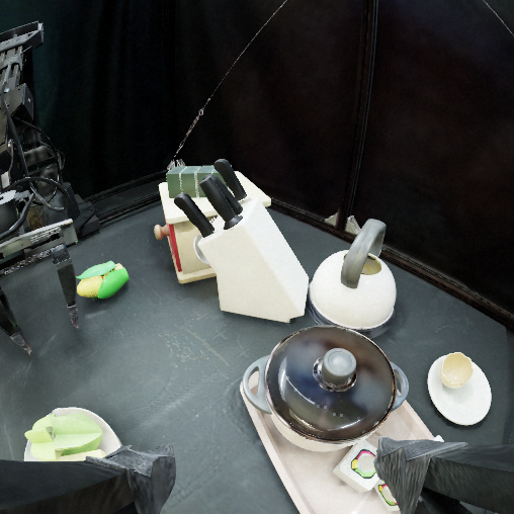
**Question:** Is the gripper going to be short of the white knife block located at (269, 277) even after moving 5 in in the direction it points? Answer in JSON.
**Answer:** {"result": true}

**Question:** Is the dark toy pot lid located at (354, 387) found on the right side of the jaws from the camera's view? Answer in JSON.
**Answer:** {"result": true}

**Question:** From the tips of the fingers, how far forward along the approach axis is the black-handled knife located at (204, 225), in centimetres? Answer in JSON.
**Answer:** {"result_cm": 20.1}

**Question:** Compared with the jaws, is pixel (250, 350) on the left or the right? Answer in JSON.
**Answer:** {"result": "left"}

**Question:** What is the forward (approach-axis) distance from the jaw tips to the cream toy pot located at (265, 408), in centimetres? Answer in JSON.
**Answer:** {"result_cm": 12.7}

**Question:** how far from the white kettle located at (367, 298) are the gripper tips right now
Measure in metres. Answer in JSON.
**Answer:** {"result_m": 0.259}

